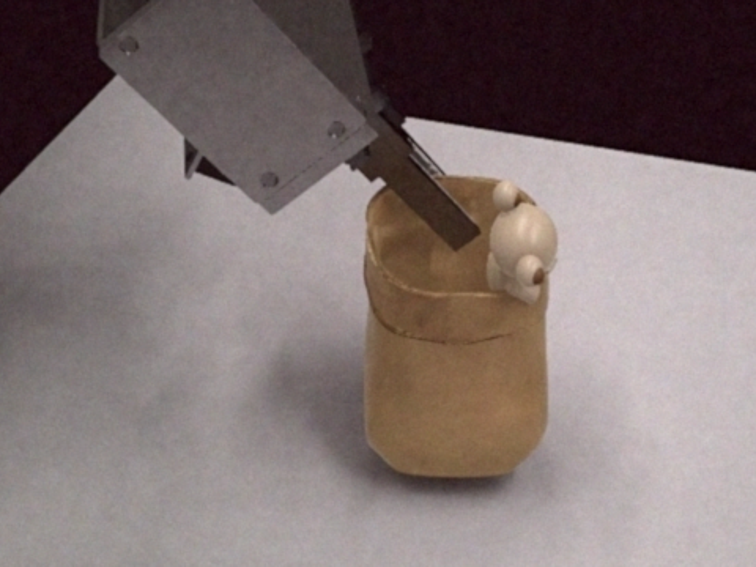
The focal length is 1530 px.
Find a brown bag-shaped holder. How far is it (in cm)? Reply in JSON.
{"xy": [422, 295], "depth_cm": 48.8}
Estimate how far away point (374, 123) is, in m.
0.447
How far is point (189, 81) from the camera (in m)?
0.428
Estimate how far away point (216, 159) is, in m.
0.444
